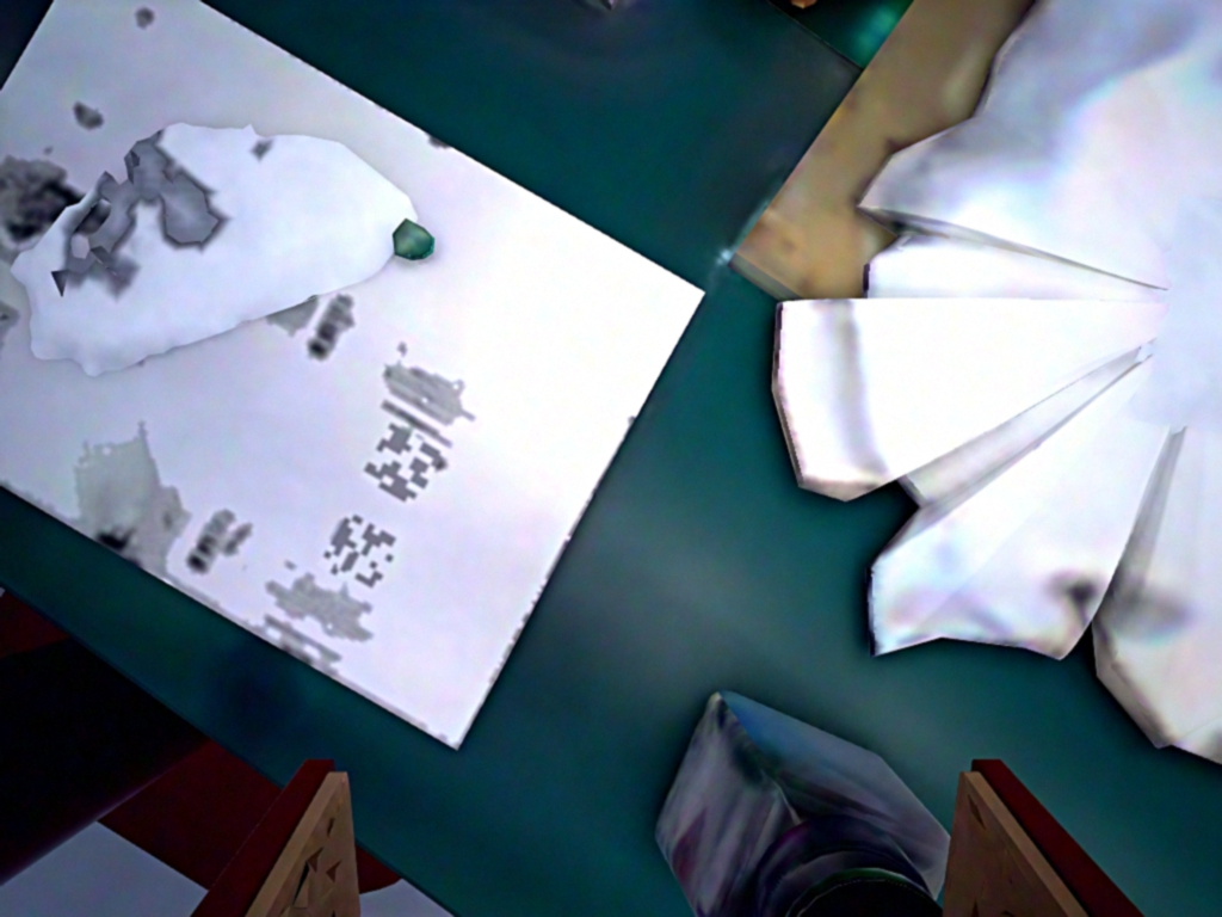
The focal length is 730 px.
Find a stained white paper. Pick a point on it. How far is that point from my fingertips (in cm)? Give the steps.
Where the fingertips would meet: pixel (652, 844), depth ≈ 9.3 cm
Stained white paper: pixel (355, 459), depth ≈ 27.3 cm
Forward = object depth - fingertip depth = 27.3 - 9.3 = 18.0 cm
Right of the fingertips ≈ -10.1 cm
Down from the fingertips ≈ -4.9 cm
Straight-line distance = √(forward² + right² + down²) = √(18.0² + (-10.1)² + (-4.9)²) = 21.2 cm
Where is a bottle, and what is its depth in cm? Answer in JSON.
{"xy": [710, 811], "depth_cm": 22.7}
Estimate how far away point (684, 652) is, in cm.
27.4
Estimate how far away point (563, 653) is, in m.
0.27
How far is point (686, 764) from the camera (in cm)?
26.2
